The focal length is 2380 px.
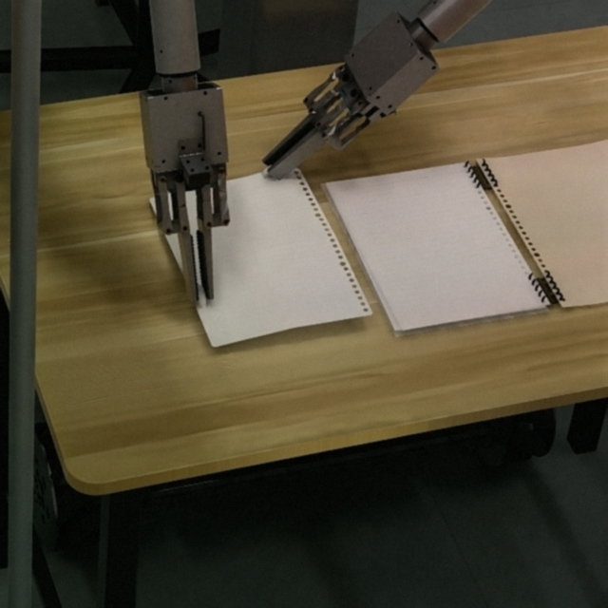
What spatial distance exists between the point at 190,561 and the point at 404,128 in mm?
777

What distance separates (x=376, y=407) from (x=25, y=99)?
0.803m

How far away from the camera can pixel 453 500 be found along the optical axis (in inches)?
134.95

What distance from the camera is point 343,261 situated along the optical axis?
2630 millimetres

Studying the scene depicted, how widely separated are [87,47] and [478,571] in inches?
45.86

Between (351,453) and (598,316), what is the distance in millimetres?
672

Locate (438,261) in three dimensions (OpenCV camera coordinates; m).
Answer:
(0.151, -0.047, 2.665)

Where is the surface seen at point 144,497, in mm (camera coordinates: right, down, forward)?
(-210, 256, 3143)

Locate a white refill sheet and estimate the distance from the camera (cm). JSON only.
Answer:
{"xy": [377, 289], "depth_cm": 262.6}

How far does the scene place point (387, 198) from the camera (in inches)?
107.78

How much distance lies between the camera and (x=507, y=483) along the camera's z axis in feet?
11.357

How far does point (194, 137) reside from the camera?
2.499 m

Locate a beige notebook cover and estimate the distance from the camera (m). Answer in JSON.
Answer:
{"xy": [574, 242], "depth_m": 2.720}

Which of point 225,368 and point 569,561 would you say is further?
point 569,561

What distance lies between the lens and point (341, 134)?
270.1 centimetres

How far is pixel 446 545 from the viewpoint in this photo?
336.3cm

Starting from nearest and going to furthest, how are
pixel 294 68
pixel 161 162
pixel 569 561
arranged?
pixel 161 162 → pixel 294 68 → pixel 569 561

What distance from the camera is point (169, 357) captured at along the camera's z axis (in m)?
2.529

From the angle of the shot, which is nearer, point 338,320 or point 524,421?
point 338,320
